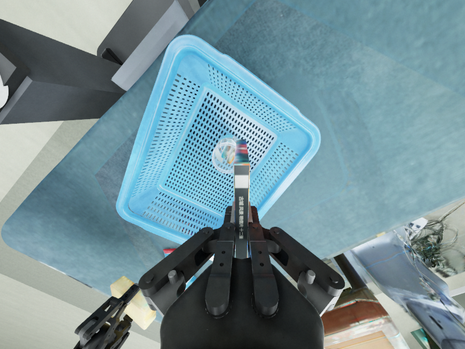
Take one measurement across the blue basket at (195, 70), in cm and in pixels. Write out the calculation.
Real size ≈ 34.8 cm
Edge pixels: (157, 234), (256, 76)
Size in pixels = √((256 − 157)² + (234 − 76)²) = 186 px
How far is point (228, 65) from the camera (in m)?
0.207
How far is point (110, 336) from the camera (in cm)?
28.2
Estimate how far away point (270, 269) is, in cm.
9.4
